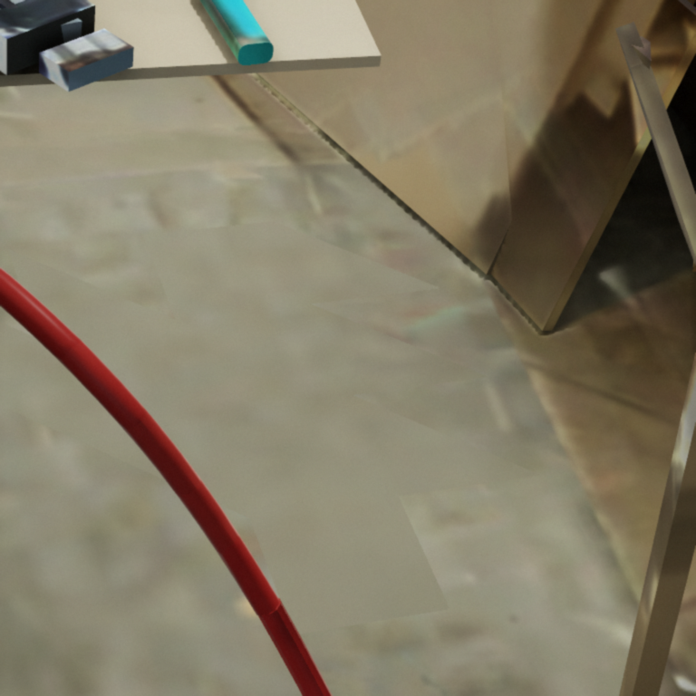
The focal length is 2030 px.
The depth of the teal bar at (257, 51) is 0.92 metres.
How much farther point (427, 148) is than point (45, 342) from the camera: 1.50 metres.
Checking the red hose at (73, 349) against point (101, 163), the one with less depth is the red hose at (73, 349).
